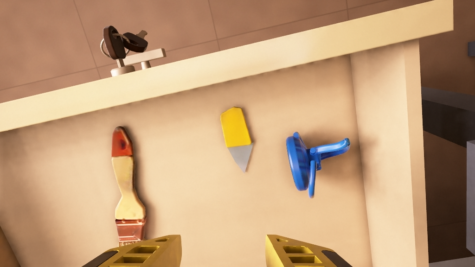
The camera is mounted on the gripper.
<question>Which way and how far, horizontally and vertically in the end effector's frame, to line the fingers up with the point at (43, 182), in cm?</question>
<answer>Go 22 centimetres left and 5 centimetres down.</answer>
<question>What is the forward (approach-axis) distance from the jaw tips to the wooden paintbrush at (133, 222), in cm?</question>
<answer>16 centimetres more.</answer>
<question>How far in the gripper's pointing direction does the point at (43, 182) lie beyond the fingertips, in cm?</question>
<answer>Approx. 17 centimetres.</answer>
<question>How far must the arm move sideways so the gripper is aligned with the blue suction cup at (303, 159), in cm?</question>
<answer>Roughly 7 centimetres right.</answer>
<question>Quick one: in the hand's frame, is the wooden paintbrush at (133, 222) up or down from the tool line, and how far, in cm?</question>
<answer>The gripper should go 9 centimetres down.</answer>
